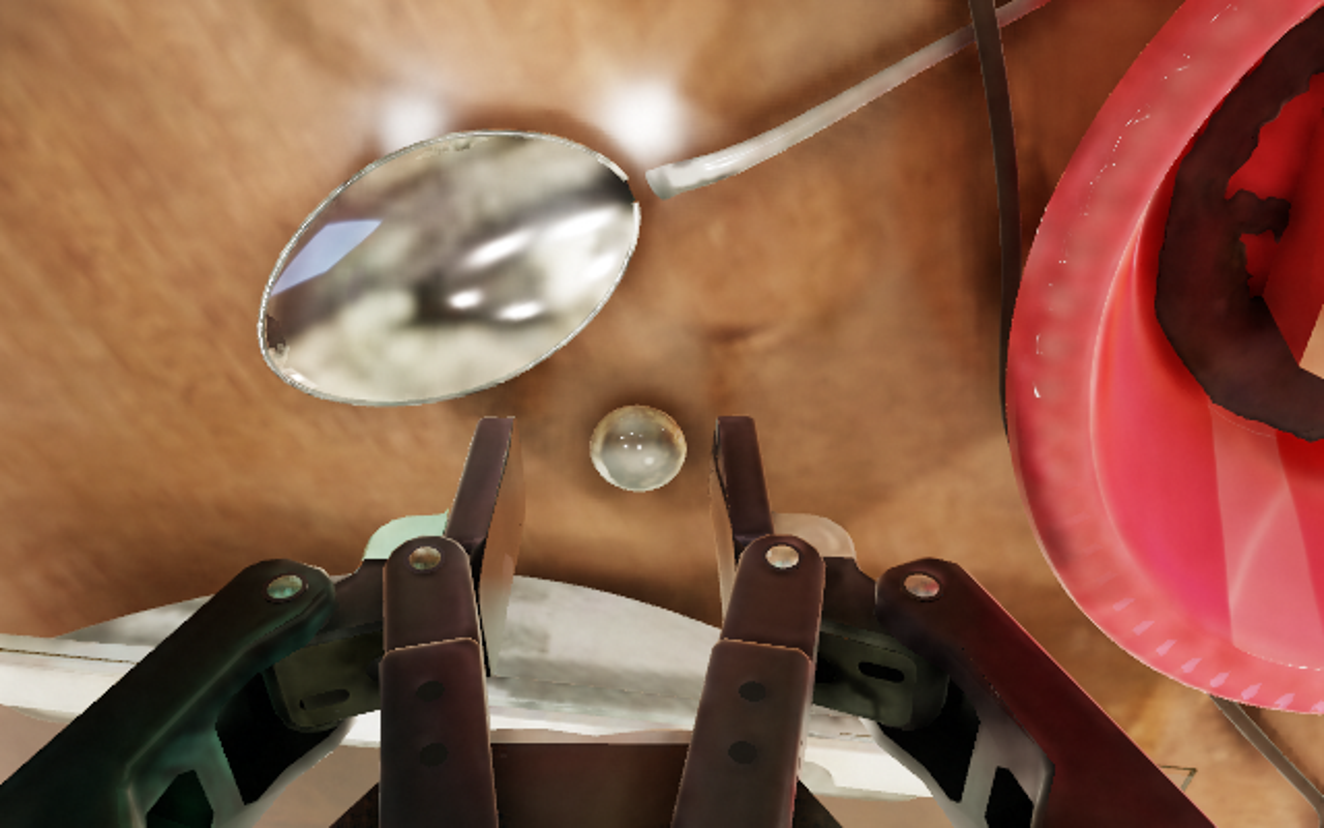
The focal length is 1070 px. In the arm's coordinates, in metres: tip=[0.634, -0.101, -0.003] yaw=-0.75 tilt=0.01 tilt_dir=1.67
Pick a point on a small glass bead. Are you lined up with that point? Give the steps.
Small glass bead: at (634, 441)
Going straight down, the gripper lands at: (616, 430)
Gap right in the image ~ 0.004 m
Gap up in the image ~ -0.001 m
Image right, in the arm's axes = (cos(yaw), sin(yaw)) = (cos(-0.75), sin(-0.75)) = (0.732, -0.682)
Image up, in the arm's axes = (-sin(yaw), cos(yaw)) = (0.682, 0.732)
Move = gap right * image right + gap up * image up = 0.004 * (0.732, -0.682) + (-0.001) * (0.682, 0.732) = (0.002, -0.003) m
New position = tip + move = (0.634, -0.101) + (0.002, -0.003) = (0.636, -0.104) m
Distance to move = sqrt(0.002**2 + (-0.003)**2) = 0.004 m
Lined up (within 0.02 m)? 0.004 < 0.02, so yes
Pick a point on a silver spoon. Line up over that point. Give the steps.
Silver spoon: at (476, 294)
Going straight down, the gripper lands at: (616, 430)
Gap right in the image ~ -0.024 m
Gap up in the image ~ 0.028 m
Image right, in the arm's axes = (cos(yaw), sin(yaw)) = (cos(-0.75), sin(-0.75)) = (0.732, -0.682)
Image up, in the arm's axes = (-sin(yaw), cos(yaw)) = (0.682, 0.732)
Move = gap right * image right + gap up * image up = -0.024 * (0.732, -0.682) + 0.028 * (0.682, 0.732) = (0.002, 0.037) m
New position = tip + move = (0.634, -0.101) + (0.002, 0.037) = (0.636, -0.064) m
Distance to move = sqrt(0.002**2 + 0.037**2) = 0.037 m
Lined up to begin with (within 0.02 m)? 0.037 >= 0.02, so no
